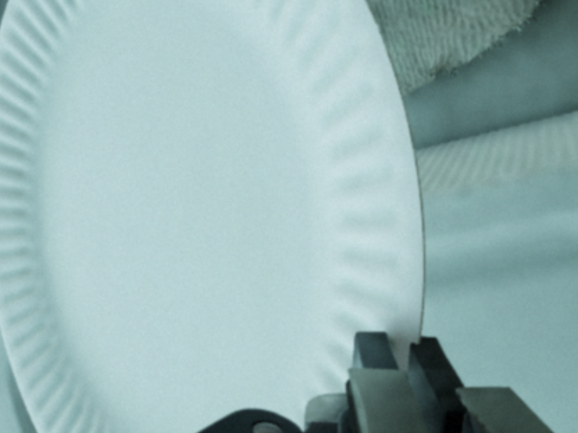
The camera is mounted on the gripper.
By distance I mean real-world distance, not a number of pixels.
From the spot at pixel (149, 118) to the spot at pixel (563, 196) it is 16.4 cm.
The direct distance between the spot at pixel (338, 56) and the spot at pixel (24, 97) works out to 16.7 cm.
The distance between the lens and the spot at pixel (352, 204) is 17.5 cm.
The z-distance from the camera to the spot at pixel (106, 145) is 26.0 cm.
The distance from the camera to the spot at pixel (149, 118) is 24.0 cm.
Depth comparison of the spot at pixel (338, 56) and the spot at pixel (441, 322): the farther is the spot at pixel (441, 322).
Measured from the camera, the spot at pixel (563, 196) is 29.1 cm away.
